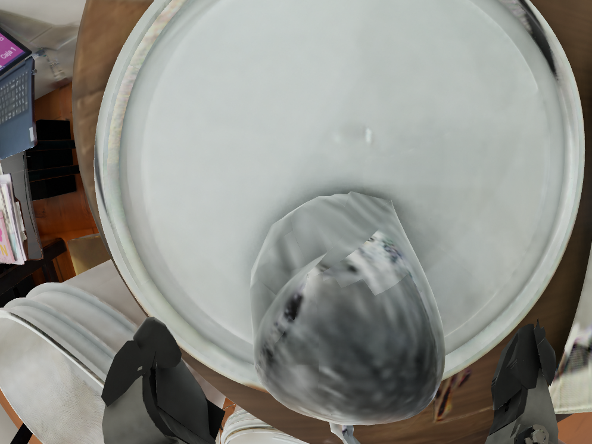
how much left or right till im lined up with the surface at (437, 50)
[A] right: 0.05 m
[B] left: 0.05 m
Answer: [A] right: 0.05 m
In which direction and by how much should the end effector translate sideways to align with the surface at (19, 324)?
[A] left: 0.39 m
[B] right: 0.39 m
Answer: [A] left: 0.39 m
what is distance of the surface at (412, 254) to the camera
[A] 0.12 m
[B] 0.23 m
Answer: [A] 0.12 m
Which way should I jog the tool to line it up with the surface at (412, 254), left or right?
[A] right
[B] left
Answer: [A] right
What is the remaining forward travel for the fingers to reach the surface at (19, 324)?
[A] 0.04 m
[B] 0.02 m
[C] 0.07 m
[D] 0.01 m
Answer: [A] 0.04 m
How far must the end effector move forward until its tips are level with the surface at (437, 50)?
[A] 0.19 m
[B] 0.10 m
Answer: [B] 0.10 m
